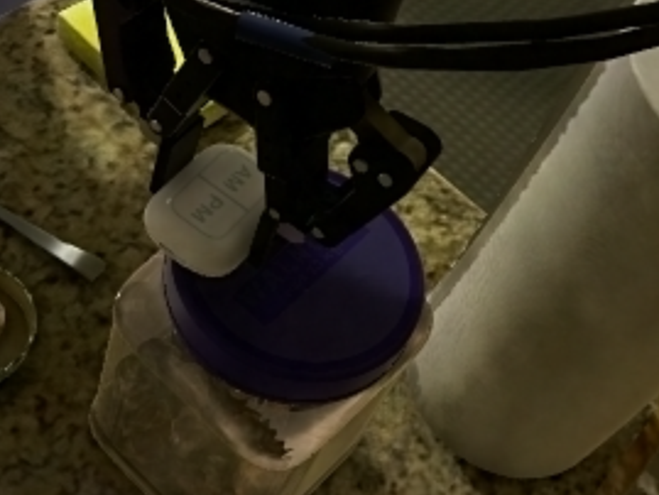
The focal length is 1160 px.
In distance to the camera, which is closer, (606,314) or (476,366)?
(606,314)

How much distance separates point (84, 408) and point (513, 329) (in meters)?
0.23

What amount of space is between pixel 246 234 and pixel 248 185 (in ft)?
0.07

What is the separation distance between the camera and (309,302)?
0.49m

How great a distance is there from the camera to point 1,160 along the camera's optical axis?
0.70 m

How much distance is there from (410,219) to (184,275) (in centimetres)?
29.8

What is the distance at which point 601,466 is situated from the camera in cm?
69.1

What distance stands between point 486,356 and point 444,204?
18.6 cm

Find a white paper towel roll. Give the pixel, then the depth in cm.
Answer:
(623, 256), 50.1 cm

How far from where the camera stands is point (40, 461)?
1.980ft

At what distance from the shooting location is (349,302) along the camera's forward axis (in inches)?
19.61

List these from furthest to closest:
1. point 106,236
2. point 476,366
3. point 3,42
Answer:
1. point 3,42
2. point 106,236
3. point 476,366

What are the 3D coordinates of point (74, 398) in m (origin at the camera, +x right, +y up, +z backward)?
(-0.138, -0.081, -0.628)

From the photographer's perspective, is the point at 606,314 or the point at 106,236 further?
the point at 106,236

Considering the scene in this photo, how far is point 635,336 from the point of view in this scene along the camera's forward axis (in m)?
0.53

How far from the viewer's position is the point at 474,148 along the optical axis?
2.16m

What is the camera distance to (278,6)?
33.3 cm

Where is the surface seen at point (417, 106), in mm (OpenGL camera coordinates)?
(167, 266, -2177)
